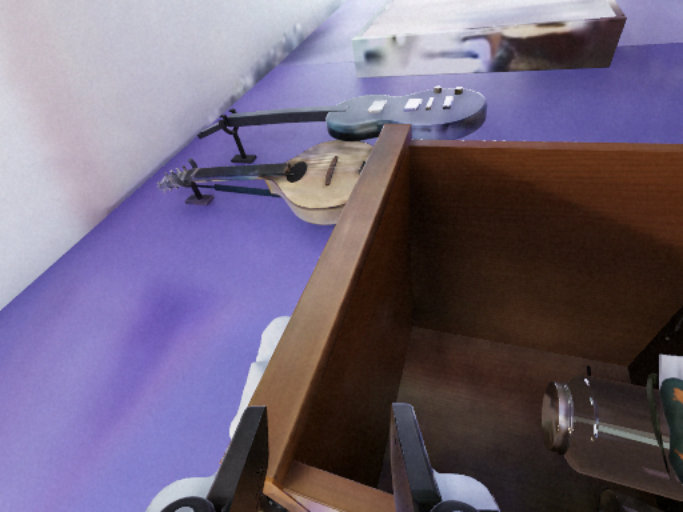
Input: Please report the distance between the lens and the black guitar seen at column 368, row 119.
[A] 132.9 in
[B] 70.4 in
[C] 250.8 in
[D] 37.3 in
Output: D
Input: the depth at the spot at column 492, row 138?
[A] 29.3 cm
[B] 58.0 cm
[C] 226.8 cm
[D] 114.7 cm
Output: D
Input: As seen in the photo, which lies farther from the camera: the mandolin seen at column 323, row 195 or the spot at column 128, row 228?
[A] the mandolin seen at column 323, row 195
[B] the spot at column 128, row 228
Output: B
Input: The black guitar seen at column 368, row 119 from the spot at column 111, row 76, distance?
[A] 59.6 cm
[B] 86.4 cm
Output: B
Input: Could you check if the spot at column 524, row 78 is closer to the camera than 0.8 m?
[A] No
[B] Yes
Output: A
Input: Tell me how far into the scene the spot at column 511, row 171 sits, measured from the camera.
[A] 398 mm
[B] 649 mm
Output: A
